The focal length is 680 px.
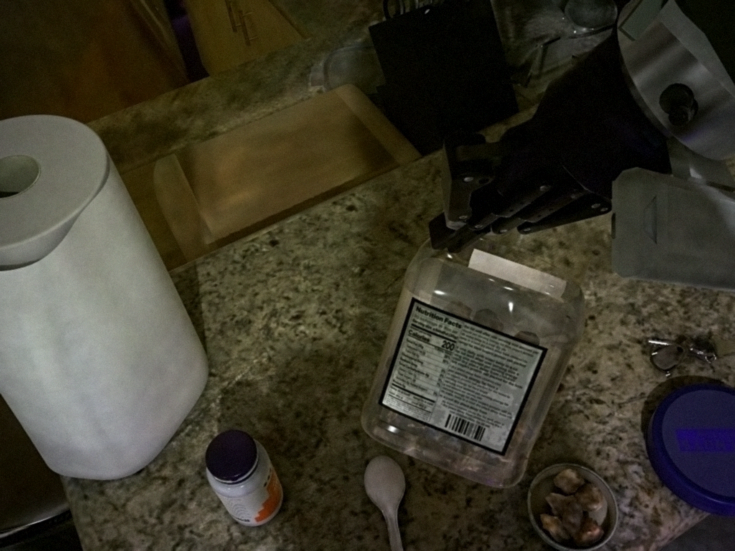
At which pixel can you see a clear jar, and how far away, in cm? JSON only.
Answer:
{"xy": [433, 395], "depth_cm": 46.6}

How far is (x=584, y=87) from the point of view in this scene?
32.8 cm

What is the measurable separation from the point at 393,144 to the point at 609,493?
0.601 m

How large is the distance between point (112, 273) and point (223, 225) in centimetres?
45.0

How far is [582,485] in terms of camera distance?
603 mm

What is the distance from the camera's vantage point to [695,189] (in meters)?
0.286

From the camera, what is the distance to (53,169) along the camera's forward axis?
473 mm

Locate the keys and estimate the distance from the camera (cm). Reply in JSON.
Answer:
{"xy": [668, 353], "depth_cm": 67.0}

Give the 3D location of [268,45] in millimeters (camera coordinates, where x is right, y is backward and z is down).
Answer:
(-232, -1609, -541)

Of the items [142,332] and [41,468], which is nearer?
[142,332]

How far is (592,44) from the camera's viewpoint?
1086 millimetres

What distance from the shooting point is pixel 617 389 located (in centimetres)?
65.8

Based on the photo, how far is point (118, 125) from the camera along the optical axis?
1.104 meters

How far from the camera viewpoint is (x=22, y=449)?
3.252ft

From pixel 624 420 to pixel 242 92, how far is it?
80.0 cm

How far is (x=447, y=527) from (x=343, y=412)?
14.3 cm

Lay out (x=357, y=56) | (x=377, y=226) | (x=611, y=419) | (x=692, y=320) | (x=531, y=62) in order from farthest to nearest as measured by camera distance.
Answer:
(x=357, y=56)
(x=531, y=62)
(x=377, y=226)
(x=692, y=320)
(x=611, y=419)

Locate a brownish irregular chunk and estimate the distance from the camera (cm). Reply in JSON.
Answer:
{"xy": [590, 529], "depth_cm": 56.4}

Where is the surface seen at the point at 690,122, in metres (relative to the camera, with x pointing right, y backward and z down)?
(0.139, -0.294, -0.066)

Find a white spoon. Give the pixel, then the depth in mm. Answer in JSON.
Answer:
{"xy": [384, 488], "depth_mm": 599}

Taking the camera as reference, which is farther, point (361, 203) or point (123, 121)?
point (123, 121)
